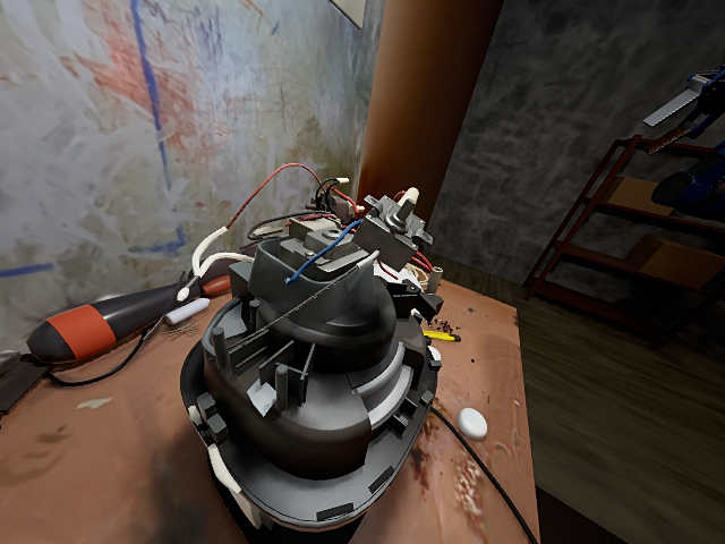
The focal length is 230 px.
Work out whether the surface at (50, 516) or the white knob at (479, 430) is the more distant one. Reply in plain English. When the surface at (50, 516) and the white knob at (479, 430) are compared by camera distance, the farther is the white knob at (479, 430).
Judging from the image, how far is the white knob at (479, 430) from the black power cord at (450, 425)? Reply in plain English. In the real scene, the white knob at (479, 430) and the black power cord at (450, 425) are separated by 1.5 in, point to point.
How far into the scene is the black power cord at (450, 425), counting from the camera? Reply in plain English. The photo places the black power cord at (450, 425) at a depth of 12.5 in.
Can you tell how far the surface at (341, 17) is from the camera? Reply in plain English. Seen from the camera, the surface at (341, 17) lies at a depth of 21.4 in.
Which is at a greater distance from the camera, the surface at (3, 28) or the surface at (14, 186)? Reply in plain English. Comparing the surface at (3, 28) with the surface at (14, 186), the object at greater depth is the surface at (14, 186).
